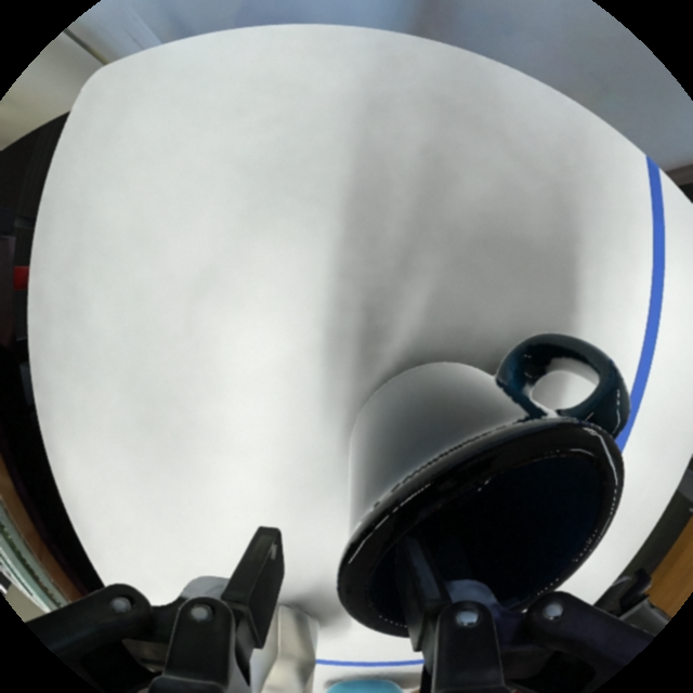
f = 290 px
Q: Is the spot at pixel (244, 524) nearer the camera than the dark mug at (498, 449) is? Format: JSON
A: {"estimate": false}
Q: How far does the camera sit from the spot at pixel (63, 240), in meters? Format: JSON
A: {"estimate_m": 0.131}
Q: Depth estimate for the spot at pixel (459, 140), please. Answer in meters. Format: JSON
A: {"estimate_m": 0.124}
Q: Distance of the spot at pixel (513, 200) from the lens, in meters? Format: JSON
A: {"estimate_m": 0.130}
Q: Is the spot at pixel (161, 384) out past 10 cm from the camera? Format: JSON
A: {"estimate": true}
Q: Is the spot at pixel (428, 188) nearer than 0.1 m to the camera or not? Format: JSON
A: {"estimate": false}
